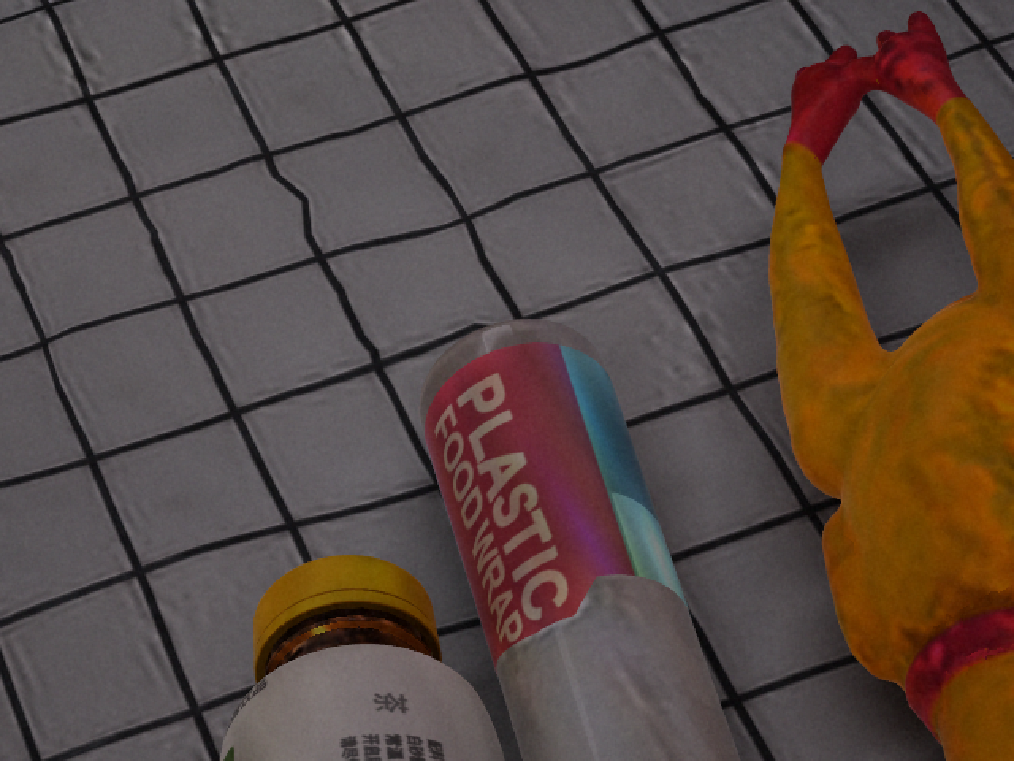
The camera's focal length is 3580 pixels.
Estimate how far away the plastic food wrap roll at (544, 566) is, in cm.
80.5
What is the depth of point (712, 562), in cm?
84.7
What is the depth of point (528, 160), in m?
0.96
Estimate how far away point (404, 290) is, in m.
0.93
